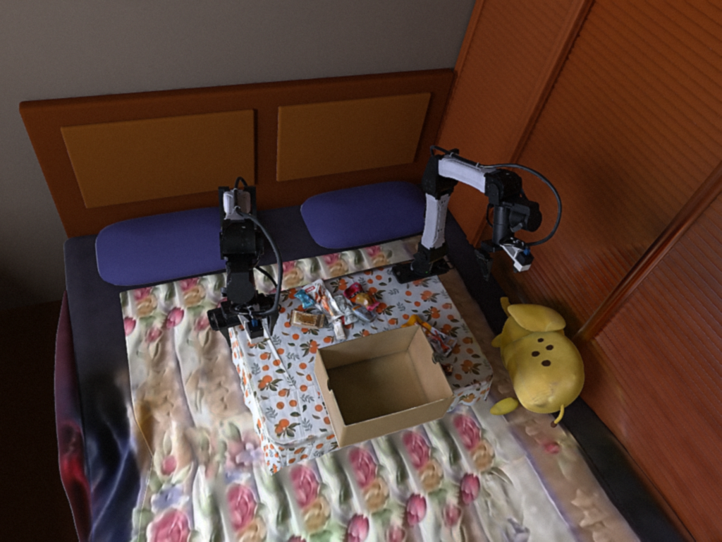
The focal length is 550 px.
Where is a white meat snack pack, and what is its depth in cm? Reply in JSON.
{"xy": [318, 296], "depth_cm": 173.2}
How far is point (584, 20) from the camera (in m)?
1.665
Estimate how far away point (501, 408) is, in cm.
185.5
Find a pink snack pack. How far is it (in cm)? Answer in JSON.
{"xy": [359, 296], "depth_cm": 174.4}
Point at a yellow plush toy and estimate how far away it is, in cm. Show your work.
Position in the image: (542, 382)
Edges: (513, 304), (565, 407)
Size in the image = √((565 - 513)² + (407 - 304)²) = 115 px
True size ≈ 38.1 cm
Distance = focal length · true size / size in the image = 550 · 38.1 / 115 = 182.2 cm
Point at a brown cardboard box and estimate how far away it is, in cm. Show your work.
Position in the image: (374, 367)
Edges: (323, 400), (440, 365)
Size in the image = √((440 - 323)² + (400 - 365)²) = 122 px
True size ≈ 33.4 cm
Distance = focal length · true size / size in the image = 550 · 33.4 / 122 = 150.6 cm
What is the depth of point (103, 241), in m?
2.009
